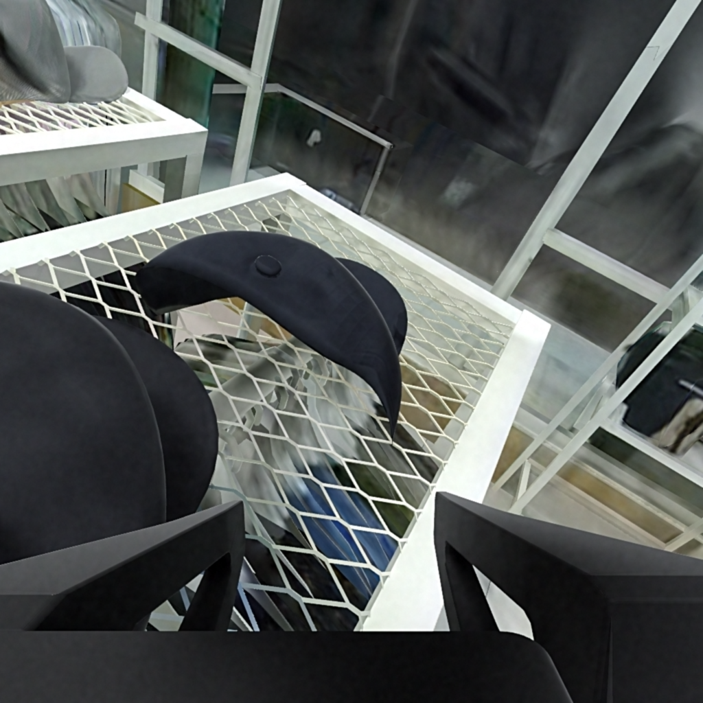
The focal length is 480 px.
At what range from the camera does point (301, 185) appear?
0.629 m

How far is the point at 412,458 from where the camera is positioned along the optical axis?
649mm

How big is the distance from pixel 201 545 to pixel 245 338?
2.225ft

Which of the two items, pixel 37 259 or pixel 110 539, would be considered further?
pixel 37 259

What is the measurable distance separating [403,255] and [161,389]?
0.371m

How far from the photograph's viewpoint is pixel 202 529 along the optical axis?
0.304 feet

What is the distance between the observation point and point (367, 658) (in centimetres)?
4.4

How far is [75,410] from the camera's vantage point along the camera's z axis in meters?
0.167

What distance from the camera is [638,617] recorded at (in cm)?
4.7

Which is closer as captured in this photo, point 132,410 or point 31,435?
point 31,435

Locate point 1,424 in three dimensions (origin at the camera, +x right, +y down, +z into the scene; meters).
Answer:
(-0.115, 0.024, 0.157)

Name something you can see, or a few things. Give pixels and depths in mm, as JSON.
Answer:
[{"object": "black cap", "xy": [277, 283], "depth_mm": 288}]

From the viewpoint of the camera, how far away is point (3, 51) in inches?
19.44

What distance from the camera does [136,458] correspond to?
0.172m

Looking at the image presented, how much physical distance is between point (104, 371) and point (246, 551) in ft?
1.119

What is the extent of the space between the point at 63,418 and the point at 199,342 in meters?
0.545

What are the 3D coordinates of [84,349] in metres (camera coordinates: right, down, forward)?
(-0.103, -0.001, 0.184)

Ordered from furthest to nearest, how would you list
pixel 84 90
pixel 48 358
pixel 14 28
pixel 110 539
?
pixel 84 90
pixel 14 28
pixel 48 358
pixel 110 539
